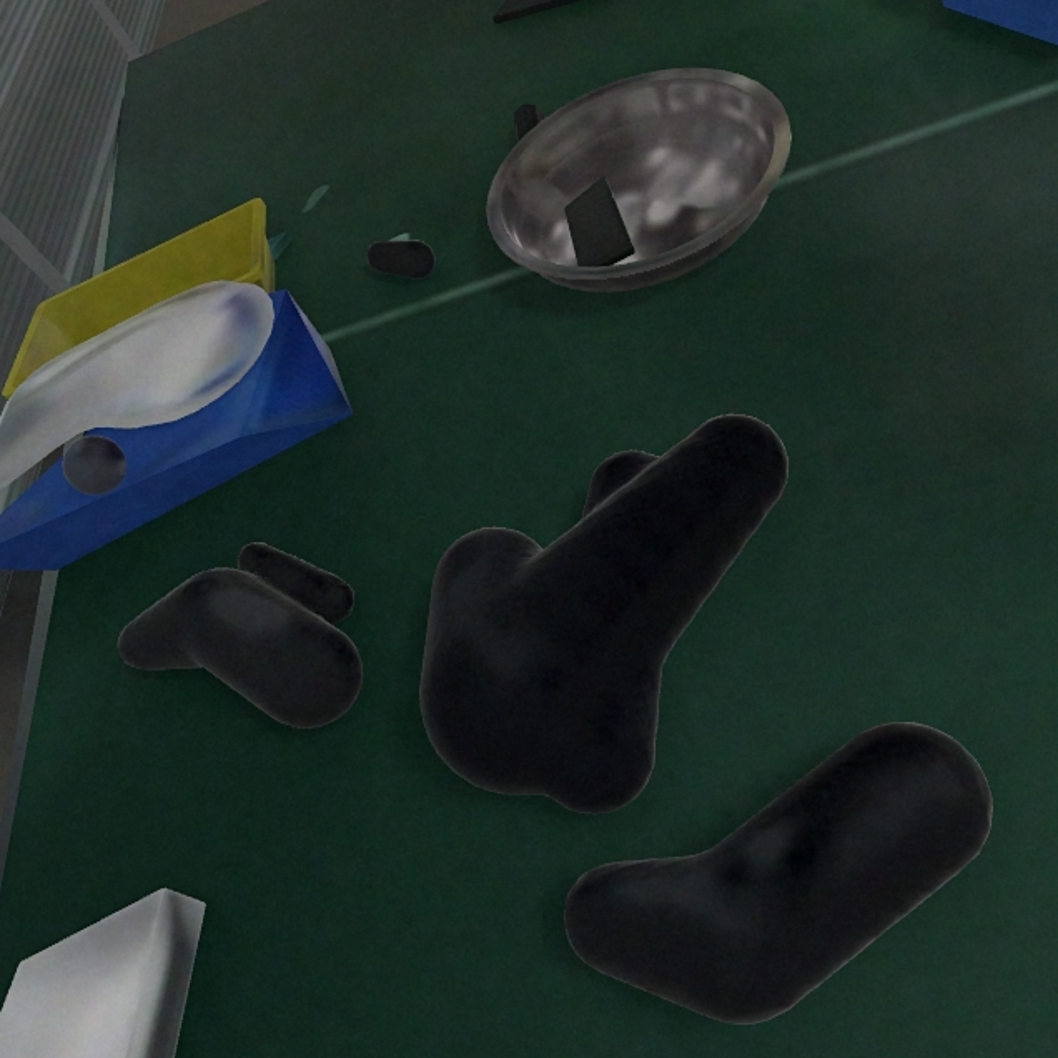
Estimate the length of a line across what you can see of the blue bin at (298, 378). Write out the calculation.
Physical span ≈ 23.0 cm
Edge pixels: (25, 570), (325, 342)
Span in pixels = sqrt((325 - 25)^2 + (570 - 342)^2) = 377 px
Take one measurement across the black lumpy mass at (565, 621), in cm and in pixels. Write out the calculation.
Physical span ≈ 16.9 cm
Edge pixels: (488, 789), (645, 452)
Span in pixels = sqrt((645 - 488)^2 + (789 - 452)^2) = 372 px
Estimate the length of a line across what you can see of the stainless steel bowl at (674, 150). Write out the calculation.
Physical span ≈ 18.6 cm
Edge pixels: (502, 250), (784, 109)
Span in pixels = sqrt((784 - 502)^2 + (250 - 109)^2) = 315 px
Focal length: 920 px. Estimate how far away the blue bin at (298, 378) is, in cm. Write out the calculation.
Depth = focal length * physical span / span in pixels = 920 * 23.0 / 377 = 56.1 cm
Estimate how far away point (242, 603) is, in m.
0.45
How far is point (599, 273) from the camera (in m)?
0.52
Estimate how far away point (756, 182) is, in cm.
56.2
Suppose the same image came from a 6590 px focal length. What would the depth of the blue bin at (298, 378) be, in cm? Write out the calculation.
Depth = focal length * physical span / span in pixels = 6590 * 23.0 / 377 = 402.0 cm
